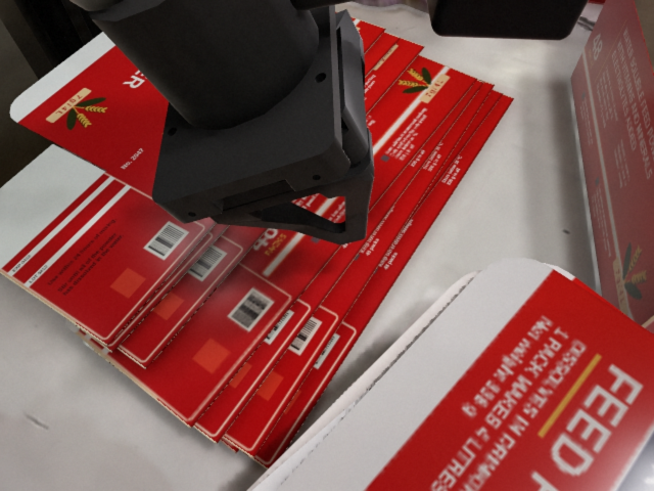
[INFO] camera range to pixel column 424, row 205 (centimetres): 35.3
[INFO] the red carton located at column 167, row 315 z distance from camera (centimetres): 30.1
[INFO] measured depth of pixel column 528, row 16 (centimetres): 14.4
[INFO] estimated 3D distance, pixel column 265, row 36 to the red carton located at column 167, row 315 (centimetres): 19.7
